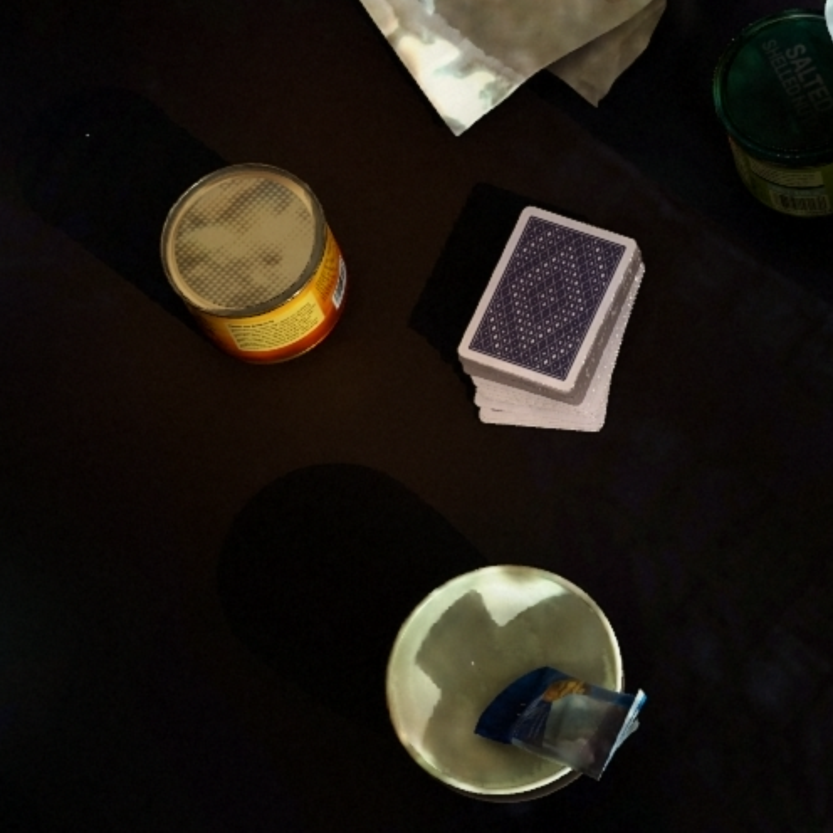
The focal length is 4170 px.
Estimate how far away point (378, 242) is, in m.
2.156
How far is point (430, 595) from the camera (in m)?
2.003
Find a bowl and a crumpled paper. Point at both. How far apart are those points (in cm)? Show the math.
Bowl: pixel (496, 645), depth ≈ 203.7 cm
Crumpled paper: pixel (474, 27), depth ≈ 218.4 cm
Difference in the image plane ≈ 31.3 cm
Depth difference = 218.4 − 203.7 = 14.7 cm
Distance = √(difference in the image plane² + depth difference²) = √(31.3² + 14.7²) = 34.6 cm
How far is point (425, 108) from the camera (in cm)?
218.3
